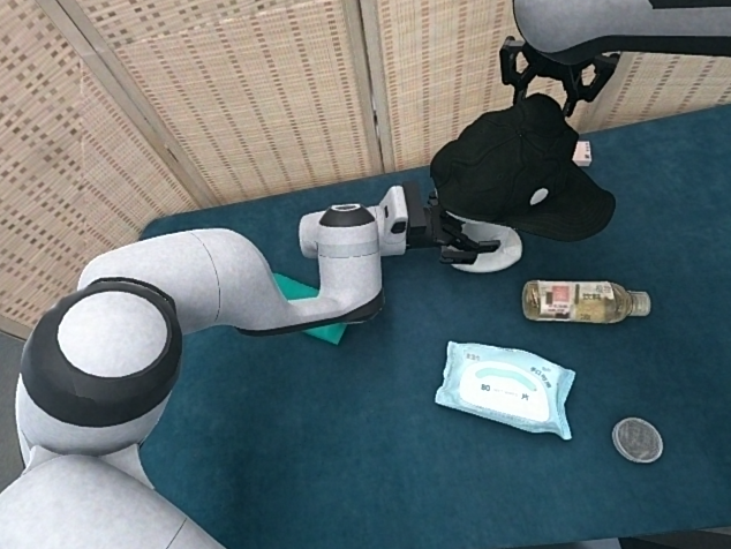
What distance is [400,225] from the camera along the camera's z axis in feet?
2.212

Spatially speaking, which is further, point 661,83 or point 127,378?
point 661,83

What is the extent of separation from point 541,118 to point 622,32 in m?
0.290

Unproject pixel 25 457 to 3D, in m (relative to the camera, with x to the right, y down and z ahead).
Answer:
(-0.264, 0.142, 0.323)

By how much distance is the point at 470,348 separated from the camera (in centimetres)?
69.6

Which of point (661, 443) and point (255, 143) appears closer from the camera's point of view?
point (661, 443)

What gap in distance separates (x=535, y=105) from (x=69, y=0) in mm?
736

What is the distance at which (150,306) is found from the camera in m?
0.310

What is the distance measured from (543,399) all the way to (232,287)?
480 millimetres

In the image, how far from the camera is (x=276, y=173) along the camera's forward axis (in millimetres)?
1097

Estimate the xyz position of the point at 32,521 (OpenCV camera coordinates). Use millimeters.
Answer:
(-200, 148, 252)

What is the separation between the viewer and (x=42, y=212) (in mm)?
768

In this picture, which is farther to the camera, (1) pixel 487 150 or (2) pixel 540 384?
(2) pixel 540 384

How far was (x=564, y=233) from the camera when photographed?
58.3 centimetres

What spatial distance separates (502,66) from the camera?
0.559 metres

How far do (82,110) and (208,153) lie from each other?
280 mm

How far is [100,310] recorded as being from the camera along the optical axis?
282mm
